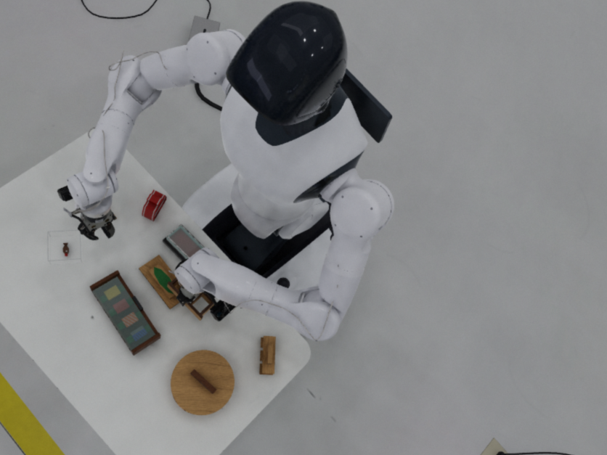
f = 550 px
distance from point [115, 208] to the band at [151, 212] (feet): 0.4
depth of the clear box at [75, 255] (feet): 5.2
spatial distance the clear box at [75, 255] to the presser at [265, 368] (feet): 2.1
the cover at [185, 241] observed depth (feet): 5.4
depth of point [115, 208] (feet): 5.5
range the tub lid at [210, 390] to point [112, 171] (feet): 2.1
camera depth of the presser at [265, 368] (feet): 5.2
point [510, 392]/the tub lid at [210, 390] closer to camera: tub lid at [210, 390]
